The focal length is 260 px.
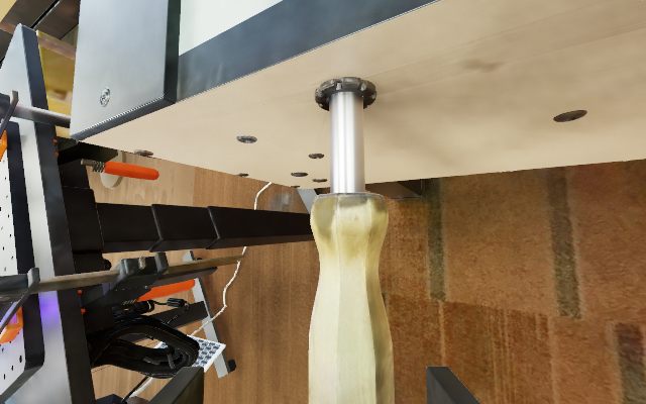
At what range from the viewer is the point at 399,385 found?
2.832 ft

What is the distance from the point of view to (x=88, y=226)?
1.144 feet

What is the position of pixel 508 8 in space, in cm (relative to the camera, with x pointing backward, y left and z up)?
(-7.6, -5.3, 5.6)

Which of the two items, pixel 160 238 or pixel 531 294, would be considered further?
pixel 531 294

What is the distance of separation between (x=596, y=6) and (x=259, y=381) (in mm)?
1401

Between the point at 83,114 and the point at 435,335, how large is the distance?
0.95 metres

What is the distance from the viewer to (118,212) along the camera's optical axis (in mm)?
401

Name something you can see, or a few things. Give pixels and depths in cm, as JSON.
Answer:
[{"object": "foosball rod", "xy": [347, 326], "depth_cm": 9.9}]

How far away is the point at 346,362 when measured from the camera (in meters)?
0.10

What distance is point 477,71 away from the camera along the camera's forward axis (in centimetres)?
10.6

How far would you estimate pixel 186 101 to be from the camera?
130 mm

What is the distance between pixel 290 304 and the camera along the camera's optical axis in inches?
43.23

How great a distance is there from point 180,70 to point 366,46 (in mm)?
97

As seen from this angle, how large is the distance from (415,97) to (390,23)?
5.3 centimetres

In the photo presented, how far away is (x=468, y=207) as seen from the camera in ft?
2.65

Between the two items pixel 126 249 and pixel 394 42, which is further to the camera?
pixel 126 249

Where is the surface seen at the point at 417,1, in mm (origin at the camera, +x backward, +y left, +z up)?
(-76, -27, 58)

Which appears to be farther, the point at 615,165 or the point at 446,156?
the point at 615,165
